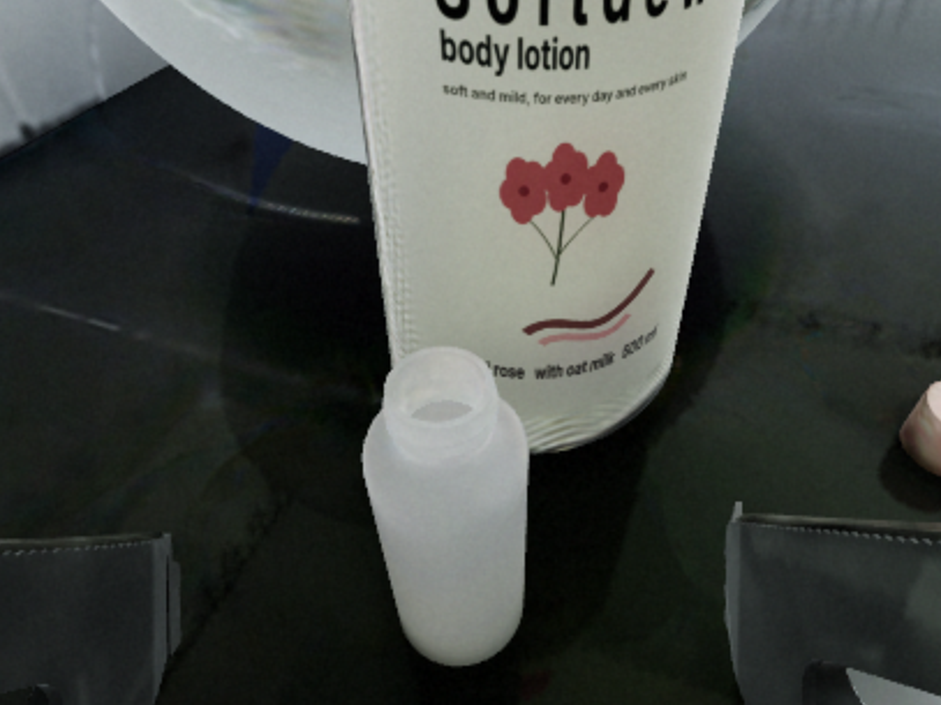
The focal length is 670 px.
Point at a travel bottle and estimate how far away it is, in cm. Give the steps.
Location: (461, 525)
Edge pixels: (372, 506), (526, 506)
Size in the image = 526 − 372 = 154 px
Actual size ≈ 3.0 cm
Distance from the camera = focal length × actual size / size in the image = 670 × 3.0 / 154 = 13.1 cm
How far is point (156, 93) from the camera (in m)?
0.41
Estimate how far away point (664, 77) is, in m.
0.14
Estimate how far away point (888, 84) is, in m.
0.42
